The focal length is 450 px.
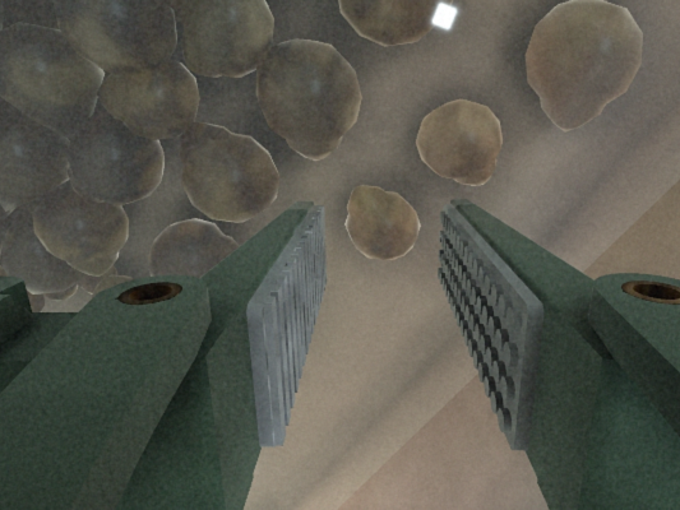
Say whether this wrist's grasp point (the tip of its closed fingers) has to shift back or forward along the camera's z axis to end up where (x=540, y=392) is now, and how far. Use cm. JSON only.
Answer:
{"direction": "back", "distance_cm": 6.5}

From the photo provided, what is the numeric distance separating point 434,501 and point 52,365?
0.469 ft

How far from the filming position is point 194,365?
42 mm

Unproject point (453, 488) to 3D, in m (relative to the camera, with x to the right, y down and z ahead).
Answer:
(0.036, 0.073, 0.139)

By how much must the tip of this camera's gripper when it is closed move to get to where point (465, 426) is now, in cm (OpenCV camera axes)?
(3.0, 5.9, 2.6)

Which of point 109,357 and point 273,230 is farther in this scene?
point 273,230

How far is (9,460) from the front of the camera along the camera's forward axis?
0.078ft

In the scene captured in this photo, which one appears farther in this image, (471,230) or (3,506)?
(471,230)

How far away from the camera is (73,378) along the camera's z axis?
0.102 ft

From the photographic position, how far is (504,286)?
0.207ft

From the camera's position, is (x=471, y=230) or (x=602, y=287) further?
(x=471, y=230)

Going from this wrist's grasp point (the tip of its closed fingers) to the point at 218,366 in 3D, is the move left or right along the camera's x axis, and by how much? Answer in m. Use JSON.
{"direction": "left", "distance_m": 0.024}

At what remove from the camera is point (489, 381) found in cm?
6.8

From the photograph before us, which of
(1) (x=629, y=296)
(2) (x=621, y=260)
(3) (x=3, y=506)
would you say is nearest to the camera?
(3) (x=3, y=506)

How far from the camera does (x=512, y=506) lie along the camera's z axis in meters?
0.115

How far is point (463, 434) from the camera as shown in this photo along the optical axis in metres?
0.145

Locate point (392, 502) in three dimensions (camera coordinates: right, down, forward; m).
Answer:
(0.020, 0.093, 0.167)

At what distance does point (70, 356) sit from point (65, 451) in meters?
0.012

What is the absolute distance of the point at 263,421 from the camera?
0.200ft

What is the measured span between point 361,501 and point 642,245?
0.148 m

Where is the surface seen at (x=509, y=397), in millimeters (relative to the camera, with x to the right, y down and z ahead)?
(23, 19, 59)

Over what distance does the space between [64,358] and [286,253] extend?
0.046 m

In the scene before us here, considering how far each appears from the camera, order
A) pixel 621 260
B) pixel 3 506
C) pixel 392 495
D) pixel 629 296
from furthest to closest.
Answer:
pixel 392 495
pixel 621 260
pixel 629 296
pixel 3 506

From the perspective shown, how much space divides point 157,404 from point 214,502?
0.021 meters

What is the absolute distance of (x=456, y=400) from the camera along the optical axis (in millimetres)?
156

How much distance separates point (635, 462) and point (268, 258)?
53 millimetres

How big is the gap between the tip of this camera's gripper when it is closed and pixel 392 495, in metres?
0.106
